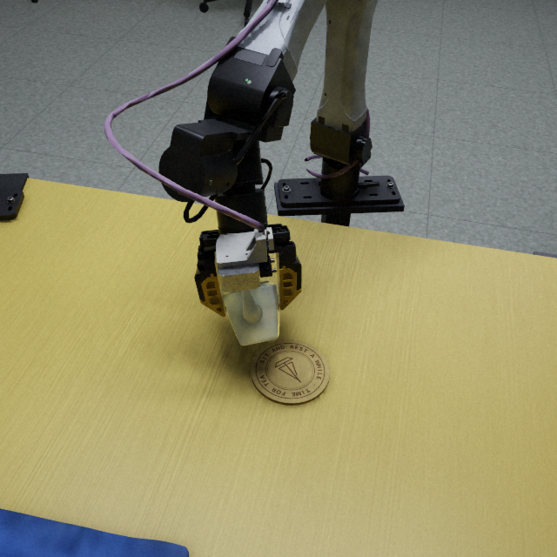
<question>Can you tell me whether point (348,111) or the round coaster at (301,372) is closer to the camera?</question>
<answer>The round coaster at (301,372) is closer to the camera.</answer>
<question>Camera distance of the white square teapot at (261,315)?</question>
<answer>The white square teapot at (261,315) sits about 660 mm away.</answer>
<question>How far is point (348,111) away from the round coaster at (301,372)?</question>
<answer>I get 374 mm.</answer>
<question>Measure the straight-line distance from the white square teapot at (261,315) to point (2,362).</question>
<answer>I'd say 333 mm.</answer>
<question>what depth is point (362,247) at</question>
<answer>That's 881 mm.</answer>
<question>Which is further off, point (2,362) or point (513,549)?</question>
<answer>Point (2,362) is further away.</answer>
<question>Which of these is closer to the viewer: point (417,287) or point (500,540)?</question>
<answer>Point (500,540) is closer to the camera.</answer>
